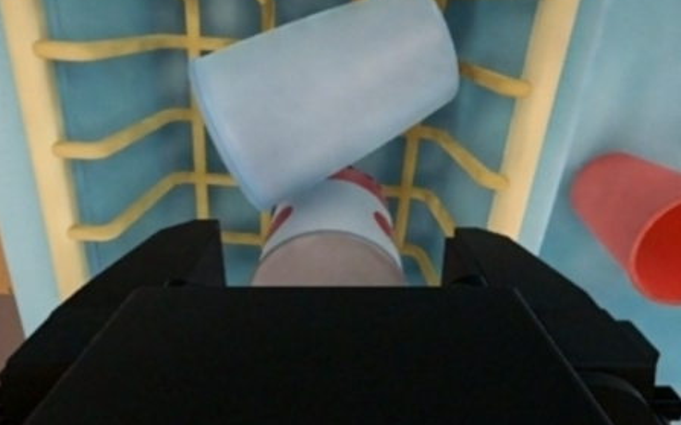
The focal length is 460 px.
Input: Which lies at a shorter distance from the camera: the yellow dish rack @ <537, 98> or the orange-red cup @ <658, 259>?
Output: yellow dish rack
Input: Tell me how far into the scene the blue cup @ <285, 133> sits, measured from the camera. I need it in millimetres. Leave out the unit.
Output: 122
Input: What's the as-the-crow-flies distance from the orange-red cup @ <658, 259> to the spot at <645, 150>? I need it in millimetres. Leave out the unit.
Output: 46
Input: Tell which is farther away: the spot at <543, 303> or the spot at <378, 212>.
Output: spot at <378, 212>
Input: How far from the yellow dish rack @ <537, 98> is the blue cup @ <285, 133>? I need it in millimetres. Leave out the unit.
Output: 64
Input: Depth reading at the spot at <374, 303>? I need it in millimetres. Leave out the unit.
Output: 32
